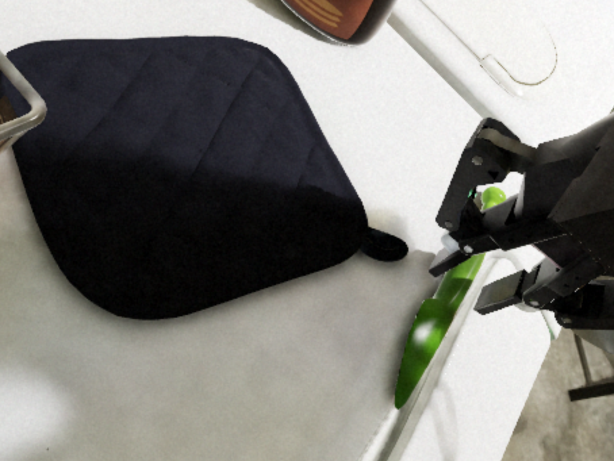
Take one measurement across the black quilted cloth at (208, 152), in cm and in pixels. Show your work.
Actual span ≈ 16.6 cm
Opposite edges: (28, 199), (319, 124)
Apparent span = √((319 - 28)² + (199 - 124)²) = 301 px
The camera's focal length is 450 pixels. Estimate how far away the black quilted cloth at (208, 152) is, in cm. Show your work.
Depth = focal length · actual span / apparent span = 450 · 16.6 / 301 = 24.8 cm
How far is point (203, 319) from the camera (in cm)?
22.4
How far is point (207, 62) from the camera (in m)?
0.28
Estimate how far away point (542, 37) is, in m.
0.44
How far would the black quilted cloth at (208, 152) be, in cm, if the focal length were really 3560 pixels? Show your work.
Depth = focal length · actual span / apparent span = 3560 · 16.6 / 301 = 196.3 cm
